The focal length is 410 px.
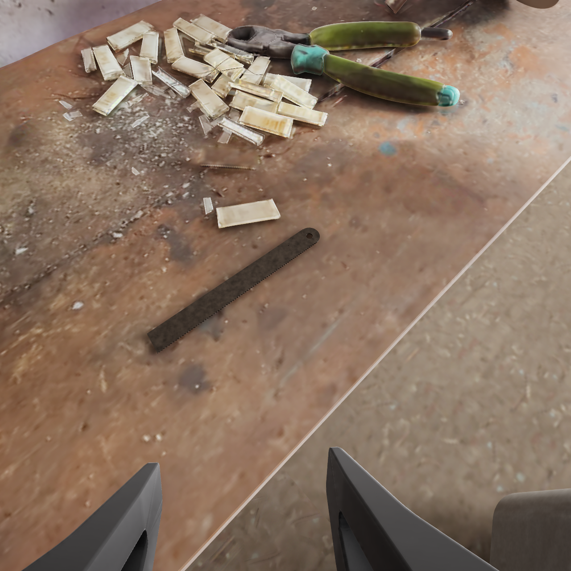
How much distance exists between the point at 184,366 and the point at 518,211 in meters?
0.23

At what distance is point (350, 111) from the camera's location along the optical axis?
0.30m

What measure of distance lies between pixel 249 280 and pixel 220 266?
0.064ft

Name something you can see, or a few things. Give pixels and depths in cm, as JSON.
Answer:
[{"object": "green handled pliers", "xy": [392, 88], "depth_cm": 29.7}, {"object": "slot insulator", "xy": [105, 54], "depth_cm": 31.6}]

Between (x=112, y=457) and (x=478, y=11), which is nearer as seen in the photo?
(x=112, y=457)

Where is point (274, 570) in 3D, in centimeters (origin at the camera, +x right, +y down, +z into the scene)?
(-1.6, 41.1, 58.5)

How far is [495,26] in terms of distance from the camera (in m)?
0.37

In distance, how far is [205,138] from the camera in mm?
282

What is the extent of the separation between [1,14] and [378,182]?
1.157ft

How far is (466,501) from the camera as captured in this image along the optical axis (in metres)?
0.64

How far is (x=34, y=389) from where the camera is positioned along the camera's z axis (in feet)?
0.63

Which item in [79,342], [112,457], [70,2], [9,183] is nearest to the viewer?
[112,457]

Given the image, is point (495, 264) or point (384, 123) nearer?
point (384, 123)

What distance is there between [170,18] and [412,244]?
29.2 cm

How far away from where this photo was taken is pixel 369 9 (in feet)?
1.24

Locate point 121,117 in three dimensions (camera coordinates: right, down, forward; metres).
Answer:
(-0.116, -0.120, 0.288)

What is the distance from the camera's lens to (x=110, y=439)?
0.603 feet

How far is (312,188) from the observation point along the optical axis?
0.868 feet
